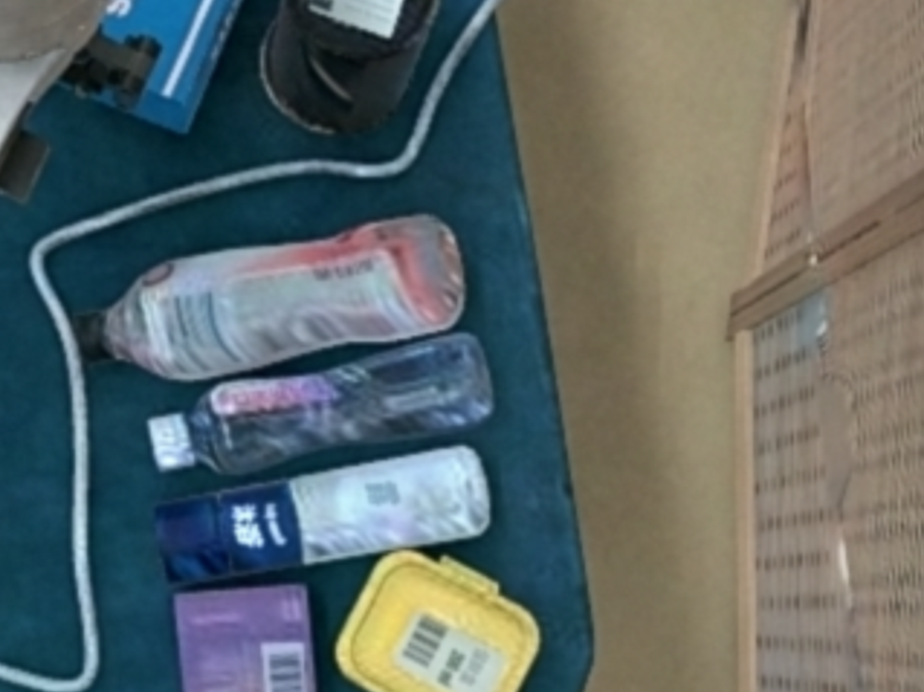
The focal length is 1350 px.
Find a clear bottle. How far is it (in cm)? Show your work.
Location: (340, 285)
Opposite edges: (110, 334), (460, 264)
Apparent span = sqrt((460 - 110)^2 + (334 - 264)^2) = 357 px
Physical span ≈ 19.1 cm
Distance from the camera = focal length * physical span / apparent span = 1350 * 19.1 / 357 = 72.2 cm
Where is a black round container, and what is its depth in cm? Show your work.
Location: (351, 10)
Opposite edges: (281, 0), (422, 47)
Apparent span = sqrt((422 - 281)^2 + (47 - 0)^2) = 149 px
Physical span ≈ 7.8 cm
Distance from the camera = focal length * physical span / apparent span = 1350 * 7.8 / 149 = 70.7 cm
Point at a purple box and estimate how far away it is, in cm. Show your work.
Location: (247, 676)
Opposite edges: (179, 660), (312, 647)
Apparent span = sqrt((312 - 179)^2 + (660 - 647)^2) = 134 px
Physical span ≈ 7.0 cm
Distance from the camera = focal length * physical span / apparent span = 1350 * 7.0 / 134 = 70.5 cm
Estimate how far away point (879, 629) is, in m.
1.176
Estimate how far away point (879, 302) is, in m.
1.199
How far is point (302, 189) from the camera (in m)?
0.786
